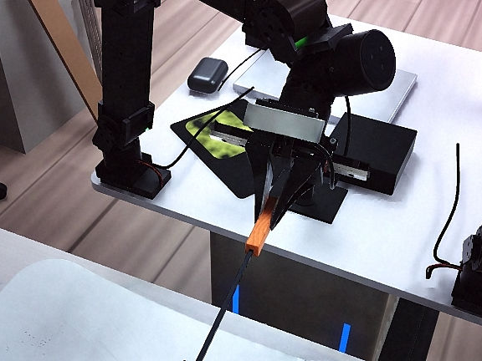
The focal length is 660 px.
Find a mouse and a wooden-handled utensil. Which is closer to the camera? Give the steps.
Mouse: at (207, 80), depth ≈ 128.7 cm
Wooden-handled utensil: at (261, 232), depth ≈ 64.4 cm
Comparison: 64.4 < 128.7
Answer: wooden-handled utensil
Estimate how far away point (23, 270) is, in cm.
88.5
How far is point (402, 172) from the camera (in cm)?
117.2
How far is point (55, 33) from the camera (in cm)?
206.3
